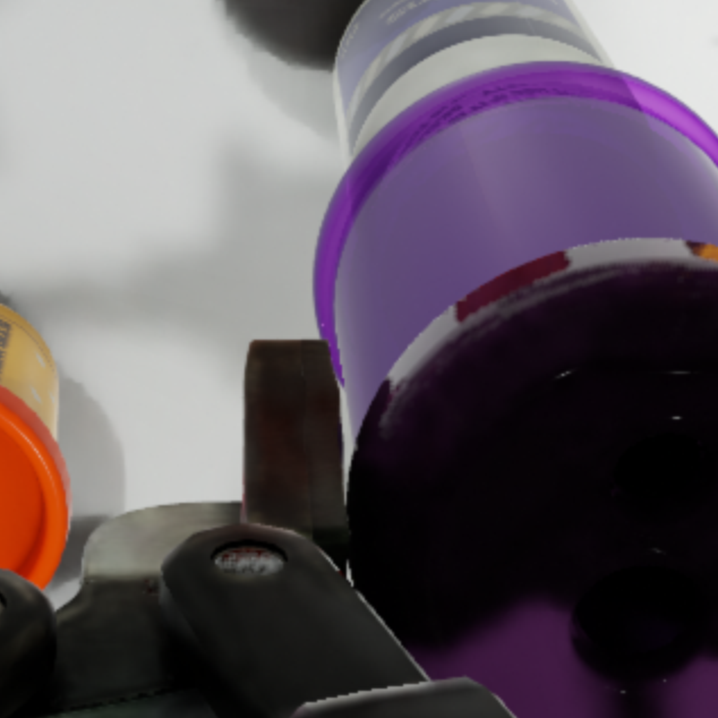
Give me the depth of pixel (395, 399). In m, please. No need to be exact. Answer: It's about 0.15 m away.
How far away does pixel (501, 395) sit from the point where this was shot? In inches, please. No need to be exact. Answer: Close to 6 in.
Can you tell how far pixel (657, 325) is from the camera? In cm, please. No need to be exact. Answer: I'd say 14 cm.
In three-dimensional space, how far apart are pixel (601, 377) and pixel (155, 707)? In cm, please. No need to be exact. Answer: ~4 cm
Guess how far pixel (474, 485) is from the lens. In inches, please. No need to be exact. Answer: Around 6 in.
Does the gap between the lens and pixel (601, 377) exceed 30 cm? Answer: no
